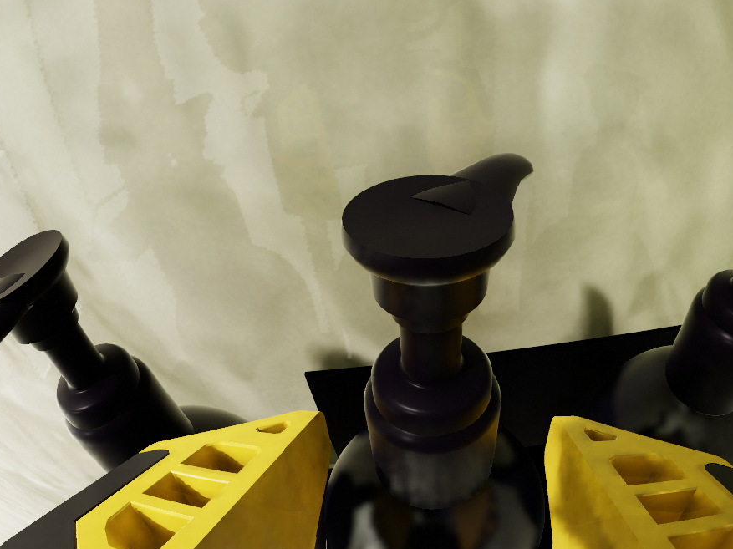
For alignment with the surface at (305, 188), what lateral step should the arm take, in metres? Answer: 0.037 left
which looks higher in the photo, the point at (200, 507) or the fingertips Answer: The fingertips
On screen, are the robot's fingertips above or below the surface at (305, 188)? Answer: Below
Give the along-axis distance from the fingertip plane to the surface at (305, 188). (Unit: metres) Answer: 0.042
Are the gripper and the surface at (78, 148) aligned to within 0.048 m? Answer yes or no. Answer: No
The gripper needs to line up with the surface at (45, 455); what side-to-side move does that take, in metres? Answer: 0.239 left
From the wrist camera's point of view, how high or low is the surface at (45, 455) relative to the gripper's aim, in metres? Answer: 0.105 down
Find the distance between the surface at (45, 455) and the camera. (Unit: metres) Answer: 0.191
